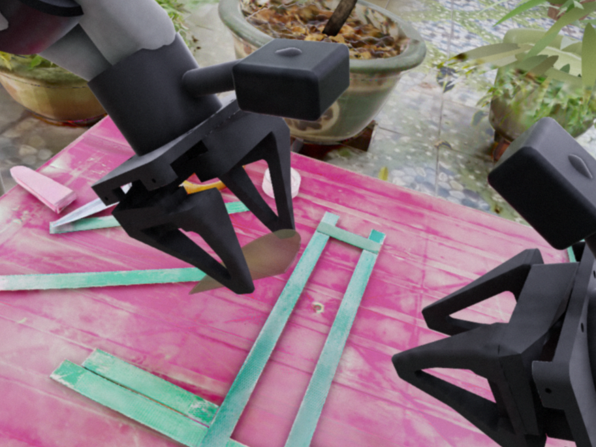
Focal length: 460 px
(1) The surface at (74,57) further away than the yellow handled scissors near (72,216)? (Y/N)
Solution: N
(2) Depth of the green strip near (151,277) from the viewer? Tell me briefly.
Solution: It's roughly 39.3 centimetres from the lens.
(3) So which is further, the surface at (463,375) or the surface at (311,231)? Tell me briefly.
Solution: The surface at (311,231) lies farther out.
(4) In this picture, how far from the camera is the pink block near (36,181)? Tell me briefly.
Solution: 44.4 centimetres.
